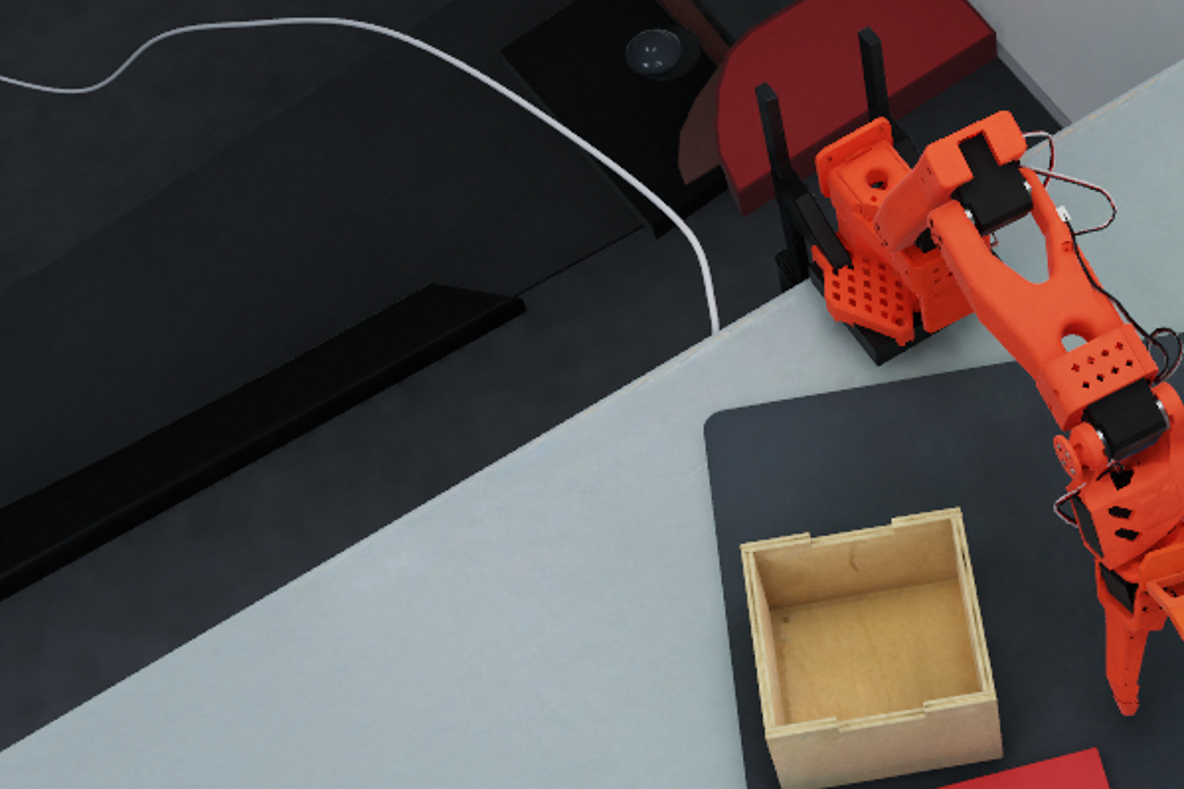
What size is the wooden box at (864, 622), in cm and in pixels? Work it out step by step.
Actual span ≈ 13.6 cm
Edge pixels: (849, 532), (890, 776)
Span in the image = √((890 - 849)² + (776 - 532)²) = 247 px
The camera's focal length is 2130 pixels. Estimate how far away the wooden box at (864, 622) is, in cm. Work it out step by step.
Distance = focal length · actual span / span in the image = 2130 · 13.6 / 247 = 117.3 cm
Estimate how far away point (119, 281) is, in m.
2.323
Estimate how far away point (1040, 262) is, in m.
1.332
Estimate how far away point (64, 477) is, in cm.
217.2
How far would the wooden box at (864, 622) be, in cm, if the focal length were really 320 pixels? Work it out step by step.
Distance = focal length · actual span / span in the image = 320 · 13.6 / 247 = 17.6 cm
